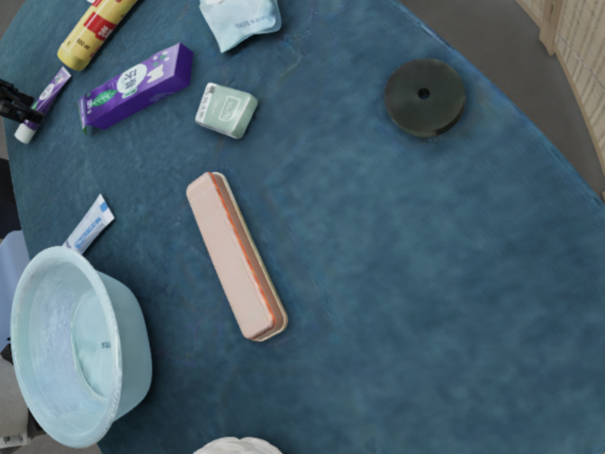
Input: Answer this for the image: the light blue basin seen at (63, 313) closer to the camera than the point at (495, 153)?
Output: no
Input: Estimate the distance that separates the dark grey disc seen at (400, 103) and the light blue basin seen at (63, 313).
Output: 551 millimetres or so.
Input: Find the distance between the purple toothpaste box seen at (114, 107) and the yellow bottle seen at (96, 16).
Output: Straight line: 200 millimetres.
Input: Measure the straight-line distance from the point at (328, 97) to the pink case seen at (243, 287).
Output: Approximately 225 millimetres.
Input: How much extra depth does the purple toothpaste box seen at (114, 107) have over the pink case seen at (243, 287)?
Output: Looks like 113 millimetres.
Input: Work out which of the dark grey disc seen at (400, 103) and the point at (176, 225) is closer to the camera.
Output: I'd say the dark grey disc seen at (400, 103).
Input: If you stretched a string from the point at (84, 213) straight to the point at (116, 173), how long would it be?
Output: Estimated: 89 millimetres.
